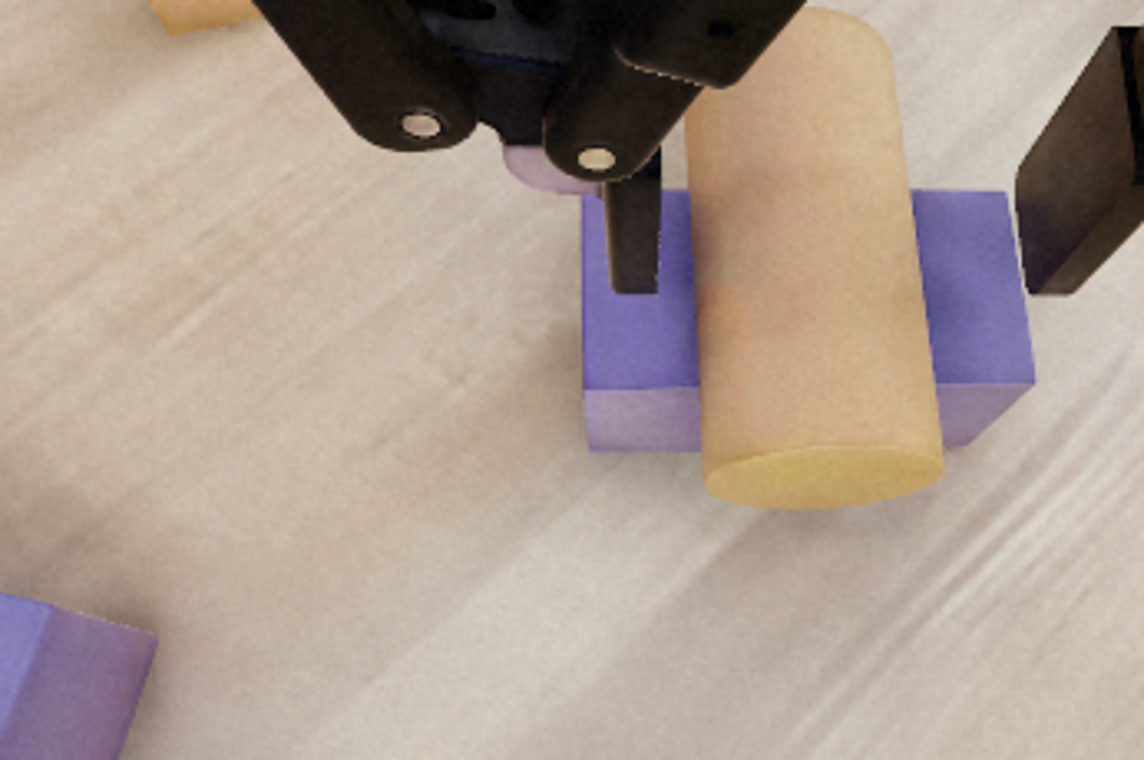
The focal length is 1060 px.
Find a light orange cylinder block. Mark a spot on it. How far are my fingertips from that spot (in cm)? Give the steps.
Where the fingertips would meet: at (834, 251), depth ≈ 16.8 cm
Light orange cylinder block: at (801, 421), depth ≈ 15.2 cm
Forward = object depth - fingertip depth = 15.2 - 16.8 = -1.6 cm
Right of the fingertips ≈ -0.7 cm
Down from the fingertips ≈ 2.7 cm
Straight-line distance = √(forward² + right² + down²) = √((-1.6)² + (-0.7)² + 2.7²) = 3.2 cm
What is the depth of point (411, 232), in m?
0.224
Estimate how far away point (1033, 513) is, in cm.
20.9
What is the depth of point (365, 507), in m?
0.205
